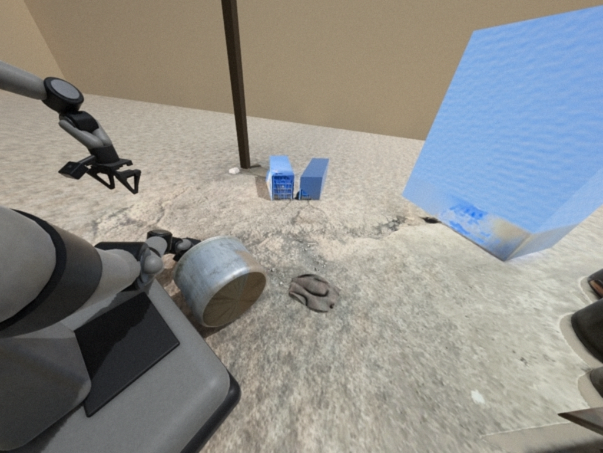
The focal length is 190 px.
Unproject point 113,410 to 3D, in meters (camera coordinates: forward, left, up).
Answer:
(0.325, 0.326, -0.319)

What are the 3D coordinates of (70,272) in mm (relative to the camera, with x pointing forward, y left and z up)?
(139, 172, -34)

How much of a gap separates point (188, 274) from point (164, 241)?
0.391ft

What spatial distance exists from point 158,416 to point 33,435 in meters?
0.15

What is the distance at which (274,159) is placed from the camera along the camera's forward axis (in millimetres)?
1533

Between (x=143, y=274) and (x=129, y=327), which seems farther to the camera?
(x=129, y=327)

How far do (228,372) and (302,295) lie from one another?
0.35m

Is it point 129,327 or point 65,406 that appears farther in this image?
point 129,327

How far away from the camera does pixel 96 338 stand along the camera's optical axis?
40.3cm

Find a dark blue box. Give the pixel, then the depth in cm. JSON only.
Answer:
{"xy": [311, 182], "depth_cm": 131.3}

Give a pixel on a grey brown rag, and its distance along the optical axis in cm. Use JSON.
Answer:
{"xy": [320, 292], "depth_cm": 74.0}

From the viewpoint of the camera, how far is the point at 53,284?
0.421ft

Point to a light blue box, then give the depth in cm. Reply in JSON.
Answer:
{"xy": [280, 190], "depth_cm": 131.1}

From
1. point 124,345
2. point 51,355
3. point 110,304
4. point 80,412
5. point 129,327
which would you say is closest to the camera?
point 51,355

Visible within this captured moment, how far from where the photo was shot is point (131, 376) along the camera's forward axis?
14.06 inches

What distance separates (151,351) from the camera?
0.39m

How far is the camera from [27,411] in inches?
10.08

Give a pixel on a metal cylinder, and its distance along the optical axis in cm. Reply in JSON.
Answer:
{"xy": [236, 278], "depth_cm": 52.8}

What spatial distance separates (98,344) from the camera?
394mm

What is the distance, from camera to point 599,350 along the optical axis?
62.5 centimetres

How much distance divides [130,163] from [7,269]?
0.65 meters
